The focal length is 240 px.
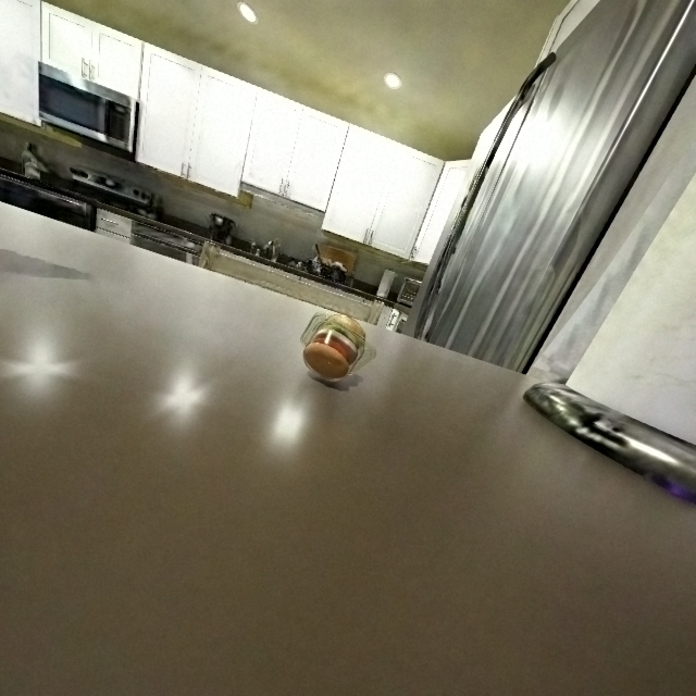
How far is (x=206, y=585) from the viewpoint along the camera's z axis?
0.036 meters

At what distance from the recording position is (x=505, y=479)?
0.296 feet

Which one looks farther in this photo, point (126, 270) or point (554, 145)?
point (554, 145)

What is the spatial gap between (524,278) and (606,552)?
58.8 cm

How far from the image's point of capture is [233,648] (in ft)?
0.103

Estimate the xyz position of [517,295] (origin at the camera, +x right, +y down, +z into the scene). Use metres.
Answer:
(0.376, -0.117, 0.528)

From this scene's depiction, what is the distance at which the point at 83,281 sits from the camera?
14.4 cm

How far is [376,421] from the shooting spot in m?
0.100

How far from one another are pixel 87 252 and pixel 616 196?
780mm

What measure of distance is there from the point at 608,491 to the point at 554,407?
0.092 metres

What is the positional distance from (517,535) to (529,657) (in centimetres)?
2.9

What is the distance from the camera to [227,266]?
1.792ft

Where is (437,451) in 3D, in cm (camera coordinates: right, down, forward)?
(3.5, 4.1, 9.3)

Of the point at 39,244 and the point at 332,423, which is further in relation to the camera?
the point at 39,244

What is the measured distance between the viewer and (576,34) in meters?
0.618

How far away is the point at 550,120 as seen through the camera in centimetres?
61.0

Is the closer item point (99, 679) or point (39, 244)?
point (99, 679)
